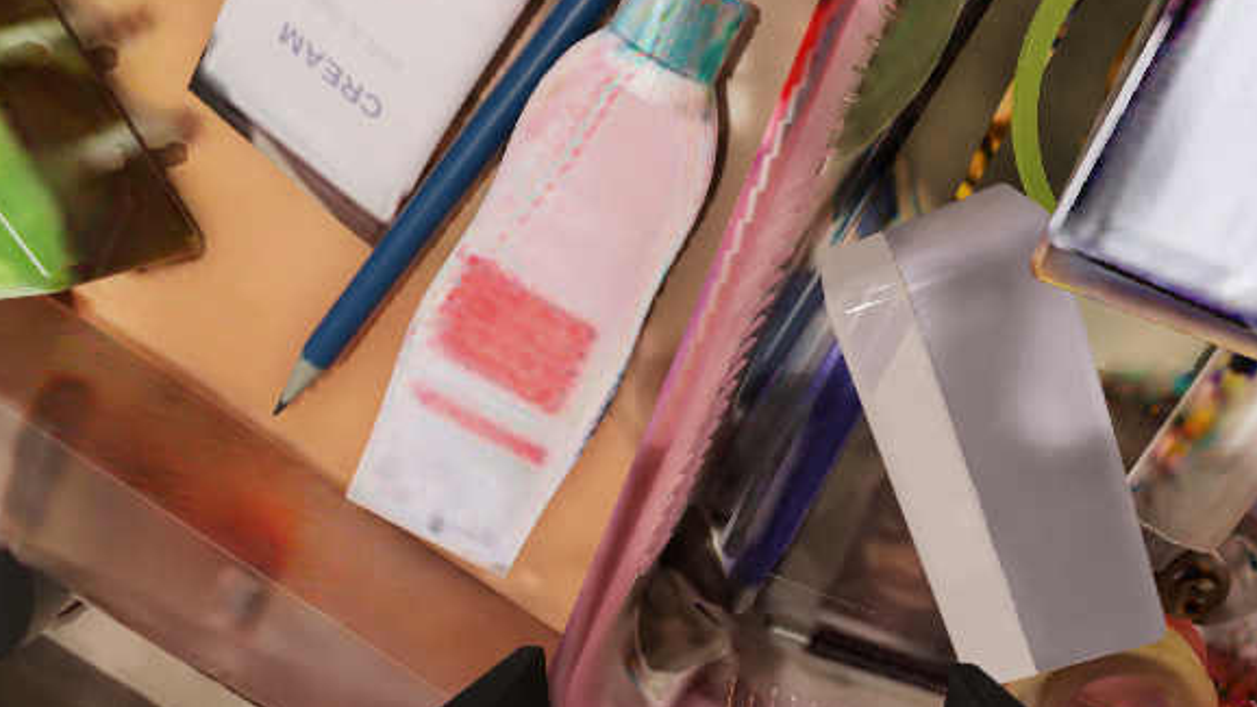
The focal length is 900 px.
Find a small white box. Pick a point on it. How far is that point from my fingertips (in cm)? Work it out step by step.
Where the fingertips would meet: pixel (745, 692), depth ~ 11.6 cm
Small white box: pixel (1042, 438), depth ~ 14.8 cm
Forward = object depth - fingertip depth = 14.8 - 11.6 = 3.2 cm
Right of the fingertips ~ 5.0 cm
Down from the fingertips ~ -3.2 cm
Distance = sqrt(forward**2 + right**2 + down**2) = sqrt(3.2**2 + 5.0**2 + (-3.2)**2) = 6.7 cm
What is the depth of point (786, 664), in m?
0.201
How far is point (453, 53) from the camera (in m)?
0.166
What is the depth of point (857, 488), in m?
0.198
